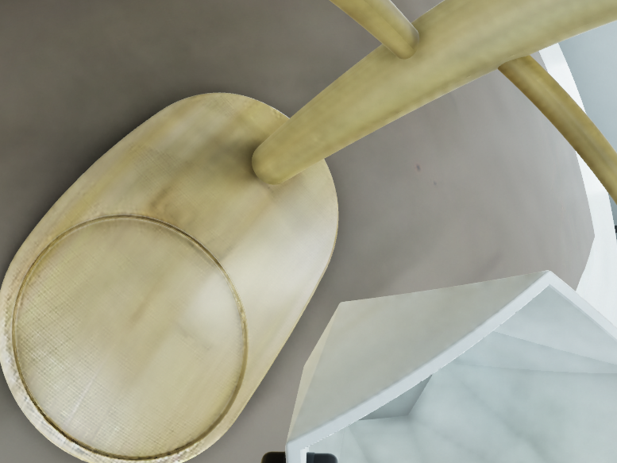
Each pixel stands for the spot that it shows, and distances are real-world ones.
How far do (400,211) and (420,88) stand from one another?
0.172m

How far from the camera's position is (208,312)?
0.541 feet

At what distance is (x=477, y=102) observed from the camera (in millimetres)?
337

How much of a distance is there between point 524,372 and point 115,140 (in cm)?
20.7

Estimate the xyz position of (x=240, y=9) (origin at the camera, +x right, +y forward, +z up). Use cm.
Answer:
(-5.0, 20.7, 15.7)

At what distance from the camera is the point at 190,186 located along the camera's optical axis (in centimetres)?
16.6

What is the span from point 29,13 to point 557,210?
2.118ft

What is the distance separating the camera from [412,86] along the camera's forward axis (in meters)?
0.092

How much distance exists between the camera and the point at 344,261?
0.225m

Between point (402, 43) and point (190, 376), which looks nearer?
point (402, 43)

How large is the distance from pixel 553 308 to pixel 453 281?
0.249 metres

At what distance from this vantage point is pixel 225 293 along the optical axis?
0.561 ft

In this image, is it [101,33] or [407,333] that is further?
[101,33]

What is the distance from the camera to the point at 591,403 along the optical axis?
57 millimetres

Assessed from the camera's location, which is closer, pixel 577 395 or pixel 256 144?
pixel 577 395

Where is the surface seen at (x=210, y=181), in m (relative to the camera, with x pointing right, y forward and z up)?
(-0.050, 0.172, 0.026)

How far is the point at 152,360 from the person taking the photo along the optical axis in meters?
0.147
